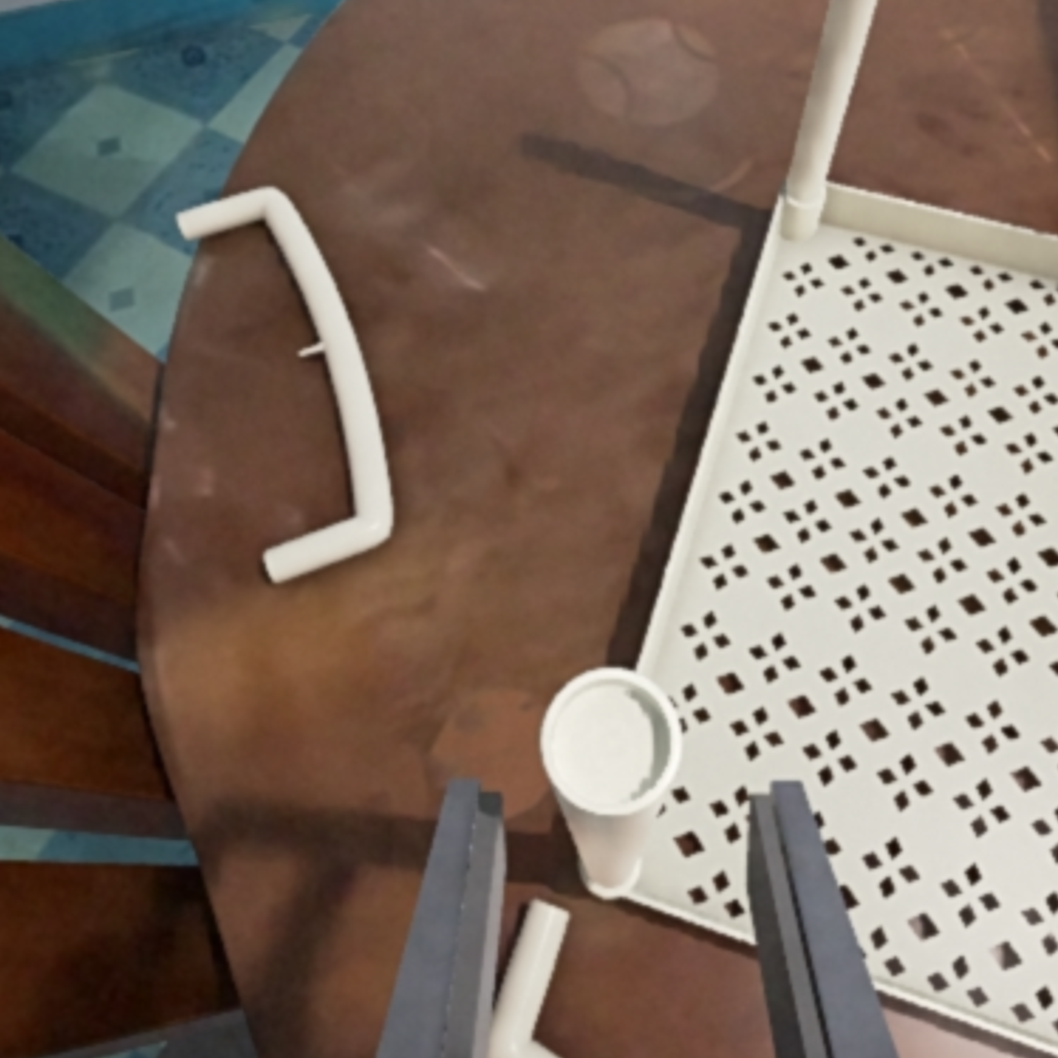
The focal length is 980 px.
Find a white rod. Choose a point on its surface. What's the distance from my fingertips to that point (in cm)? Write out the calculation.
Where the fingertips would meet: pixel (624, 828), depth ≈ 13.2 cm
White rod: pixel (606, 779), depth ≈ 11.0 cm
Forward = object depth − fingertip depth = 11.0 − 13.2 = -2.2 cm
Right of the fingertips ≈ -0.3 cm
Down from the fingertips ≈ -1.5 cm
Total distance = √(forward² + right² + down²) = √((-2.2)² + (-0.3)² + (-1.5)²) = 2.7 cm
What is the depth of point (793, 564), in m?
0.379
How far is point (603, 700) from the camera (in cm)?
11.4
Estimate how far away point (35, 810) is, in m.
0.331
